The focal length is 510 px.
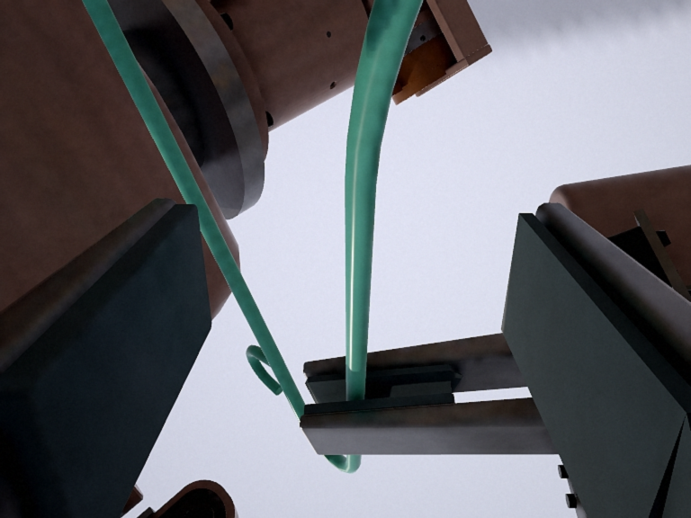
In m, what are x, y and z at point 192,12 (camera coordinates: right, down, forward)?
(-0.075, -0.121, 0.250)

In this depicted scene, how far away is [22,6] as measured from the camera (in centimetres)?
18.6

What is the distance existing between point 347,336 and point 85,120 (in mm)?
152

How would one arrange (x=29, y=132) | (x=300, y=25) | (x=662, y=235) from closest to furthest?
(x=662, y=235)
(x=29, y=132)
(x=300, y=25)

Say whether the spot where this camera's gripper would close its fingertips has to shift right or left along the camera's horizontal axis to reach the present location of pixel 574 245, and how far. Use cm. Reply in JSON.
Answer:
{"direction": "right", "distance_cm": 2.6}

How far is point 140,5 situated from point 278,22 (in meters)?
0.084

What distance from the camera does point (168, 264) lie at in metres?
0.064

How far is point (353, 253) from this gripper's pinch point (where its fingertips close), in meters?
0.018

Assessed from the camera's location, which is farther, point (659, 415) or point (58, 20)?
point (58, 20)

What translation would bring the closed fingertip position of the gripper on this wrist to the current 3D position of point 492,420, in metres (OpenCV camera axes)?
(0.037, 0.041, 0.054)

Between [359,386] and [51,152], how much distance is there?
150 mm

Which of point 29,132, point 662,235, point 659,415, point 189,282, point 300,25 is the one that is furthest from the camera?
point 300,25

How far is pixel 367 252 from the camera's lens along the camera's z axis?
98mm

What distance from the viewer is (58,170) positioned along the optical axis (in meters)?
0.198

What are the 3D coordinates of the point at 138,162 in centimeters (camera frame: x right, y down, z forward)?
(-9.0, -4.2, 22.1)

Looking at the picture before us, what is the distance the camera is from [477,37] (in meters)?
0.389

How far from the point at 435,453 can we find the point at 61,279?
0.415 feet

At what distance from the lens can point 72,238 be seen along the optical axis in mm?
204

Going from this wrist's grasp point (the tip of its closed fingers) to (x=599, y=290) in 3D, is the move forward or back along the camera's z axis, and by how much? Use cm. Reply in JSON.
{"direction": "back", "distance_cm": 2.7}

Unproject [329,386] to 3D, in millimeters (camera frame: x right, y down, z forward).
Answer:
(-5, 38, 154)

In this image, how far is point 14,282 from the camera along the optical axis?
193 millimetres

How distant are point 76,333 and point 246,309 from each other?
0.134 metres

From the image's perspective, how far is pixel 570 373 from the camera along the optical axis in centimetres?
5.6

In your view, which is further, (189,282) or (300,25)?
(300,25)

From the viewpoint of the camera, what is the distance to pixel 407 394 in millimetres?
158

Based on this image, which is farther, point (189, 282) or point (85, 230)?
point (85, 230)
